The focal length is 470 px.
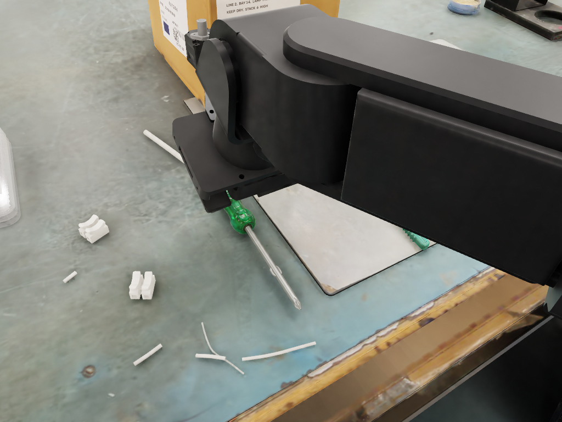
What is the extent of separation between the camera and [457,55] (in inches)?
8.23

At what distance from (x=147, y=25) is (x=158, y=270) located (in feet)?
1.669

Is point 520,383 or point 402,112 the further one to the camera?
point 520,383

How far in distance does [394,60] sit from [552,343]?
52.62 inches

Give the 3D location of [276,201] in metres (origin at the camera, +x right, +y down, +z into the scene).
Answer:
(-0.004, -0.009, 0.476)

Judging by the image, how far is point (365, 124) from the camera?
206mm

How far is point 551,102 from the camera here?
0.182 m

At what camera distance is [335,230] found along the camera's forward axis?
451mm

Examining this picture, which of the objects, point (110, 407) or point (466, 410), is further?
point (466, 410)

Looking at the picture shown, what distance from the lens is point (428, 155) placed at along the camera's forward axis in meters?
0.198

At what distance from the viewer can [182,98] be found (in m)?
0.611

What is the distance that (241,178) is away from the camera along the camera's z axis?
0.347 metres

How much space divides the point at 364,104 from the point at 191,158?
170mm

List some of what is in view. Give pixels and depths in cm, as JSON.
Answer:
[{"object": "white terminal block", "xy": [150, 281], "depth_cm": 38.7}, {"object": "green handled screwdriver", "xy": [243, 216], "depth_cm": 43.4}, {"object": "long white tube", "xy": [163, 144], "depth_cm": 52.9}, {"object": "connector", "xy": [87, 231], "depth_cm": 42.0}]

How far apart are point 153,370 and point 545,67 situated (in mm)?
702

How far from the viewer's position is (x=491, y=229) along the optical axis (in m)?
0.202

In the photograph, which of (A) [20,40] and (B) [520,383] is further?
(B) [520,383]

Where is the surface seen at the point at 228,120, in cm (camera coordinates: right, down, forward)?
(-3.1, -5.3, 27.6)
